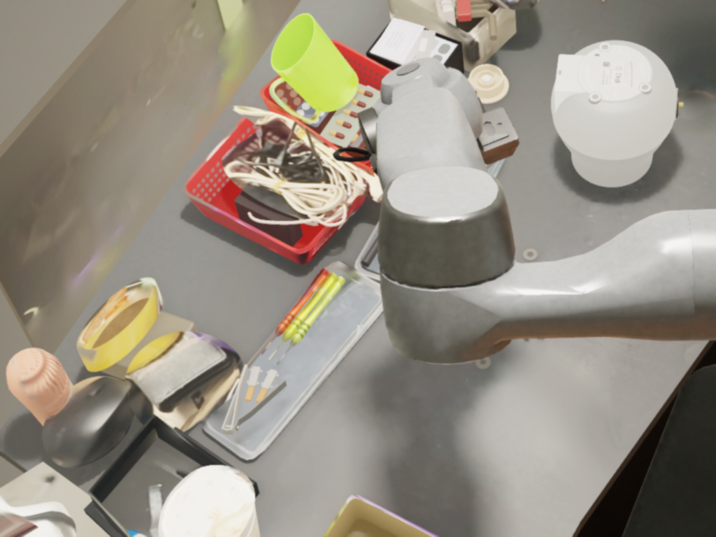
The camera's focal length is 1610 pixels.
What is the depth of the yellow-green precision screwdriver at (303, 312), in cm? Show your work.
True size ≈ 12.5 cm
Opposite edges: (269, 359), (334, 273)
Apparent size = sqrt((334 - 269)^2 + (359 - 273)^2) = 108 px
Distance = focal length * true size / apparent size = 1610 * 12.5 / 108 = 186.3 cm
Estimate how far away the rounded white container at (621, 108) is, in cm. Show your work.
True size ≈ 13.5 cm
Opposite edges: (553, 119), (674, 81)
Apparent size = sqrt((674 - 553)^2 + (119 - 81)^2) = 127 px
Distance = focal length * true size / apparent size = 1610 * 13.5 / 127 = 171.1 cm
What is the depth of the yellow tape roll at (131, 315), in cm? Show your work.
True size ≈ 11.4 cm
Opposite edges: (83, 361), (157, 286)
Apparent size = sqrt((157 - 83)^2 + (361 - 286)^2) = 105 px
Distance = focal length * true size / apparent size = 1610 * 11.4 / 105 = 174.8 cm
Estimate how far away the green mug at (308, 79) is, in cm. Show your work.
True size ≈ 10.7 cm
Opposite edges: (277, 38), (333, 111)
Apparent size = sqrt((333 - 277)^2 + (111 - 38)^2) = 92 px
Distance = focal length * true size / apparent size = 1610 * 10.7 / 92 = 187.2 cm
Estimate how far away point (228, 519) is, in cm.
149.9
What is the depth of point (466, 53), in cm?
191.3
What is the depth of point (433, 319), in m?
1.057
